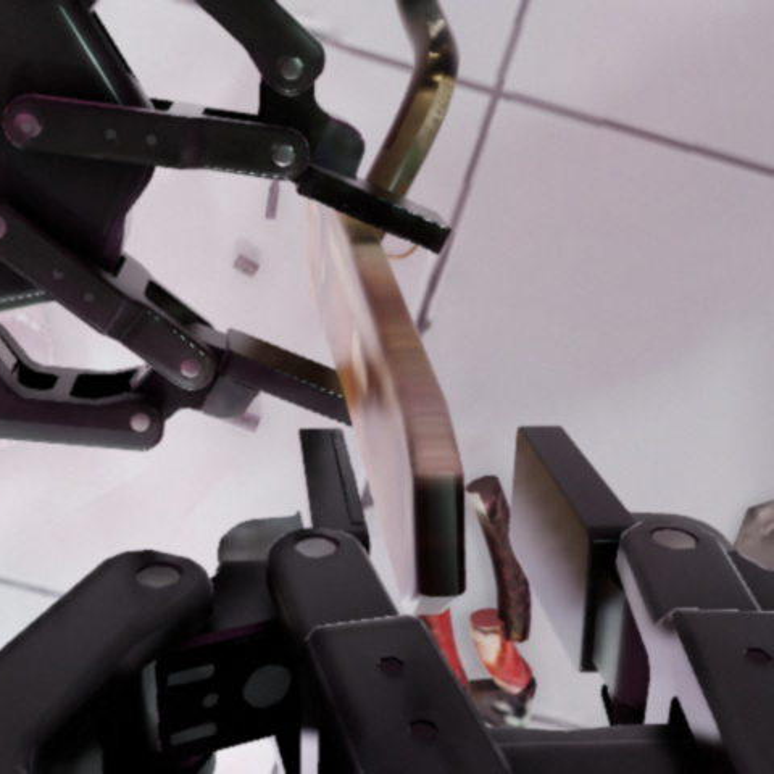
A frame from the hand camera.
**My fingers need to get to the brown handle plate at [360, 300]. Left or right, up or down, forward or back, by how much each?**
left by 0.5 cm; up by 1.4 cm; forward by 5.8 cm

**My fingers vs the spot at pixel [65, 66]: how far apart, left to right?**
left by 6.8 cm

**remaining end effector advance to the spot at pixel [65, 66]?**
9.4 cm

**Is moving up or moving down in the wrist cam view what aims the gripper at the spot at pixel [65, 66]?**
up

